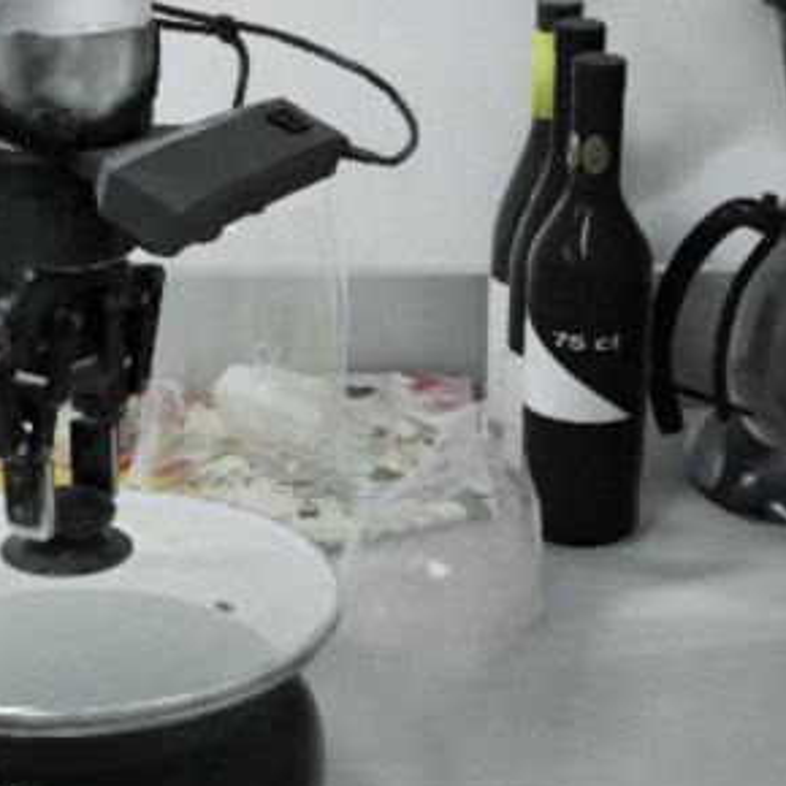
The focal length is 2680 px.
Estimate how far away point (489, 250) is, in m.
1.80
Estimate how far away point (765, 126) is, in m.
1.77
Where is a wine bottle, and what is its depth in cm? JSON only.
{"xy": [570, 405], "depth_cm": 158.2}
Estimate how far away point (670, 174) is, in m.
1.78
